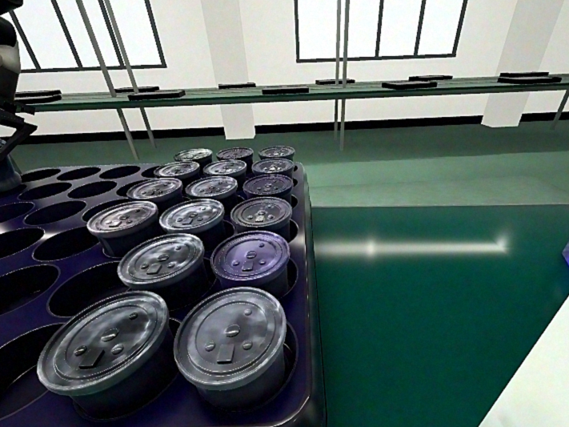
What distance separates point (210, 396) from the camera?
16.2 centimetres

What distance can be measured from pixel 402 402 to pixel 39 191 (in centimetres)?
66.8

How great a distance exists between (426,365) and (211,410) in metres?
0.231

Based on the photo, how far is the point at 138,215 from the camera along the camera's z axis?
0.328 meters

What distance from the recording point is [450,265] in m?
0.396

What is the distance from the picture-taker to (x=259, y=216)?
0.980 ft

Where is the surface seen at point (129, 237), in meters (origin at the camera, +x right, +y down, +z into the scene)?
(-0.171, 0.027, 0.307)

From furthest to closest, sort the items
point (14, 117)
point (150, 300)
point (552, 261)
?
point (14, 117)
point (552, 261)
point (150, 300)

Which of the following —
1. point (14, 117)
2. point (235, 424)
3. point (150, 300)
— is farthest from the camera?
point (14, 117)

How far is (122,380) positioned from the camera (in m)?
0.162

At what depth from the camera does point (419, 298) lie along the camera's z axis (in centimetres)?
34.7

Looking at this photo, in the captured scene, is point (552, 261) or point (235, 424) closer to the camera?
point (235, 424)

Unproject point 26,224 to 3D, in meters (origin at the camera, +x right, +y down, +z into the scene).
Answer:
(-0.357, 0.016, 0.395)

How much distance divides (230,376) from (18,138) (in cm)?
56.5

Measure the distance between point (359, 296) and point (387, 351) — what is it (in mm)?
83

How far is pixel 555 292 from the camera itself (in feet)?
1.092

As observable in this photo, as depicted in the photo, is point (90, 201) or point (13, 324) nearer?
point (13, 324)

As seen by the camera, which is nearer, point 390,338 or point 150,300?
point 150,300

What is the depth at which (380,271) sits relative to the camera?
0.398m

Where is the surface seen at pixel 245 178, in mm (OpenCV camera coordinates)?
(-64, -61, 458)

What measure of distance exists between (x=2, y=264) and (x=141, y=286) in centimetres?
22.0

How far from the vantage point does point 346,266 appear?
41.7 centimetres
